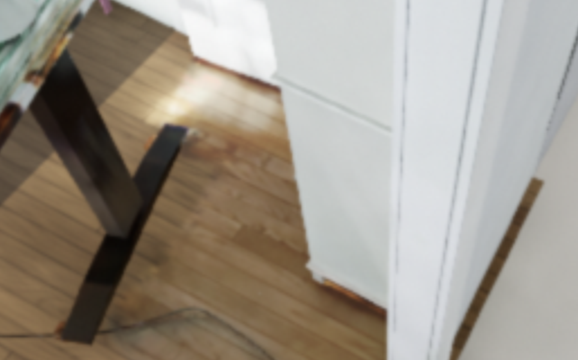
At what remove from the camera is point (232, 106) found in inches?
90.88

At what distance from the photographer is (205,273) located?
6.670ft

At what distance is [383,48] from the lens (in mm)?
1050

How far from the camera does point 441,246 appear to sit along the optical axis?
1077 millimetres

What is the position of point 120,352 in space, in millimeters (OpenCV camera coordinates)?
(-392, 414, 1949)

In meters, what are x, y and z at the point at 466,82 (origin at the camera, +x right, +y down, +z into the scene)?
(0.188, -0.104, 0.754)

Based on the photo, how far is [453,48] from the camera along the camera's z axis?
72.5 centimetres

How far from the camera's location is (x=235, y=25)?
7.213 ft

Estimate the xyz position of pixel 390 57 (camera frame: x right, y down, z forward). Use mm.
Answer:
(148, -180, 1056)

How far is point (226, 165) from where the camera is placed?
2201 millimetres

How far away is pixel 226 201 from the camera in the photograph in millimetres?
2139

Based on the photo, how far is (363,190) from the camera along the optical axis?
56.47 inches
